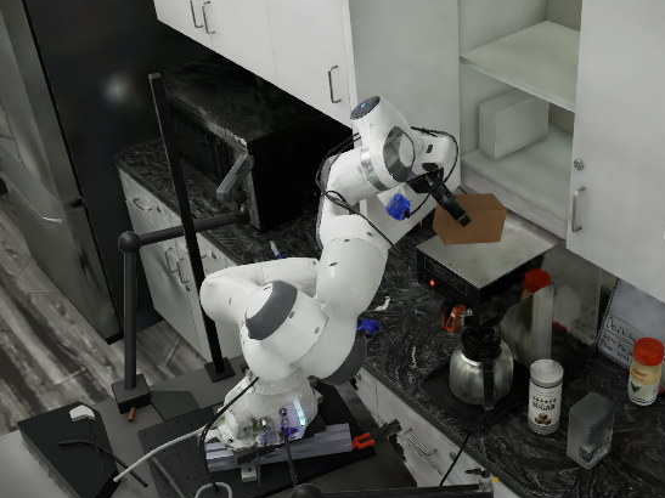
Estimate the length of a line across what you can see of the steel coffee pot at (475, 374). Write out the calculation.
Physical size ≈ 15.7 cm
Edge pixels: (449, 368), (512, 368)
Size in pixels = 512 − 449 = 63 px
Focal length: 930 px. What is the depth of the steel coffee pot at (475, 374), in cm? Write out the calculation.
Distance = focal length × physical size / size in pixels = 930 × 15.7 / 63 = 231.8 cm
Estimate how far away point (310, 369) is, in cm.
153.2
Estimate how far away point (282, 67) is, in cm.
280.8
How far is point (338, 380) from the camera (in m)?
1.54
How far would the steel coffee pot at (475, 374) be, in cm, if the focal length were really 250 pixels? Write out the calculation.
Distance = focal length × physical size / size in pixels = 250 × 15.7 / 63 = 62.3 cm
